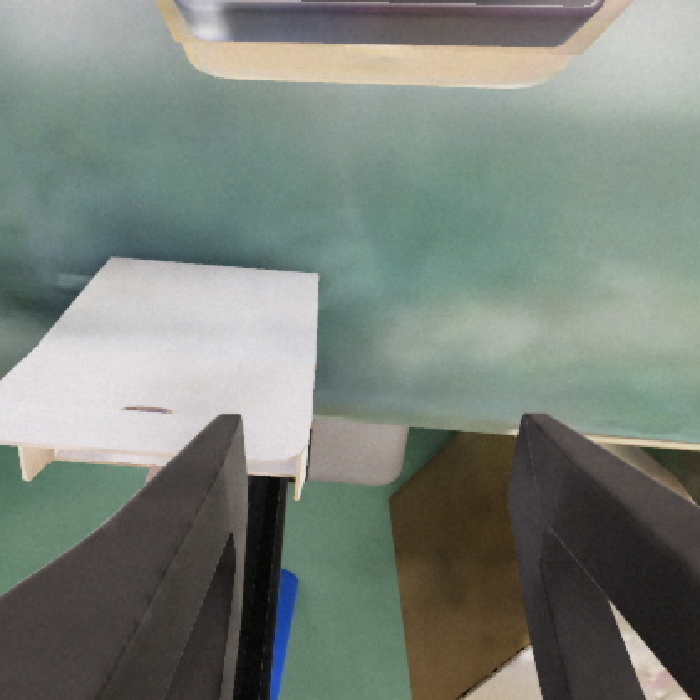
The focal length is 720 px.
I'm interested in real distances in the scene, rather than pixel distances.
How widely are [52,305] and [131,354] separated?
0.425ft

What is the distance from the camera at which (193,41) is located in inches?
7.24

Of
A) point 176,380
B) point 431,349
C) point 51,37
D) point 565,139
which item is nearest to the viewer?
point 176,380

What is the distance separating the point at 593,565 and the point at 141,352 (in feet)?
0.74

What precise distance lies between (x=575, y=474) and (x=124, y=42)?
12.26 inches

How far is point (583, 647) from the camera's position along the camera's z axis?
0.08m

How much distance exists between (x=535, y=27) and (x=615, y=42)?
23.0 centimetres

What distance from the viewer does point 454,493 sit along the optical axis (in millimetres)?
1232

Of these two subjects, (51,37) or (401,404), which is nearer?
(51,37)

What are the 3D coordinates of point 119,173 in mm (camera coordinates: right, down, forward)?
(-109, -84, 342)

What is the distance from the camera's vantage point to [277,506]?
812mm

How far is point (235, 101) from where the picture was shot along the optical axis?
1.082ft

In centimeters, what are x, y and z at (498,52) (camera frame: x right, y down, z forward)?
(3.7, -7.5, 18.8)

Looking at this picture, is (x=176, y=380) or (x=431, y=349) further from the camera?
(x=431, y=349)

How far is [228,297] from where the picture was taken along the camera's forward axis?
326 mm

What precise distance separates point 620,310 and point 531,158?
0.10 meters

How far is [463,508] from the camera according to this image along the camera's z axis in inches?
46.63

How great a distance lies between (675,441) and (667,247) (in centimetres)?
11.7

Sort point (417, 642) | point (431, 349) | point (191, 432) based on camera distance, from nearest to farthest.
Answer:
point (191, 432)
point (431, 349)
point (417, 642)

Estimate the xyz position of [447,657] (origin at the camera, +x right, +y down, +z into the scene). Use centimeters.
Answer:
(13.6, 42.7, 99.1)

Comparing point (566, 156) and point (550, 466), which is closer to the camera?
point (550, 466)

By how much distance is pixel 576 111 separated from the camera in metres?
0.34

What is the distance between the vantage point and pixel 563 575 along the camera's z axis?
0.08m
